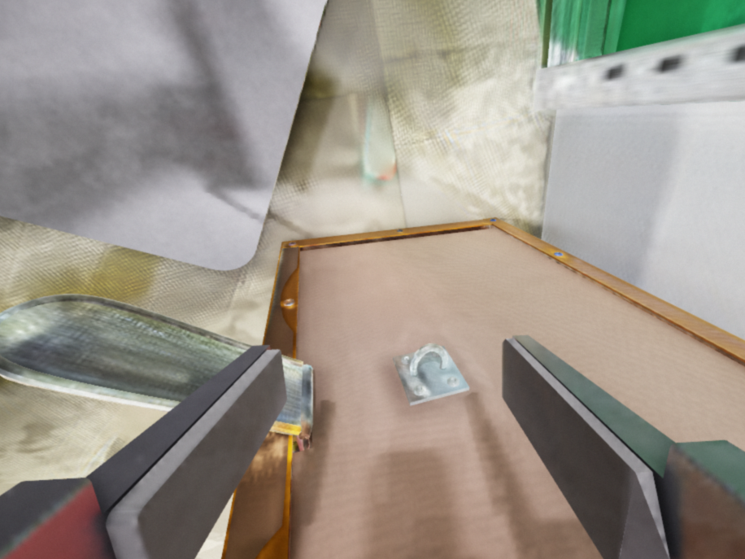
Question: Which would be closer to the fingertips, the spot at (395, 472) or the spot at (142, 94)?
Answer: The spot at (395, 472).

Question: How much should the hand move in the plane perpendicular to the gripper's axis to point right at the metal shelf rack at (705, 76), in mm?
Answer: 186 millimetres right; 119 millimetres up.

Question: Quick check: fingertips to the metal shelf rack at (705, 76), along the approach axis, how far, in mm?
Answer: 123 millimetres.

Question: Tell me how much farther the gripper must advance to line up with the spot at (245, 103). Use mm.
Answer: 185 millimetres.

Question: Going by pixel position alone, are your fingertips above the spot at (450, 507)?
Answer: Yes.

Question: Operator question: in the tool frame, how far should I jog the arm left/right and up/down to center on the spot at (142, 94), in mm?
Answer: 168 millimetres left; 120 millimetres up.

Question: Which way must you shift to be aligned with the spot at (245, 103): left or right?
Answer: Left.

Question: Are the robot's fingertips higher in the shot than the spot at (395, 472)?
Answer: Yes.

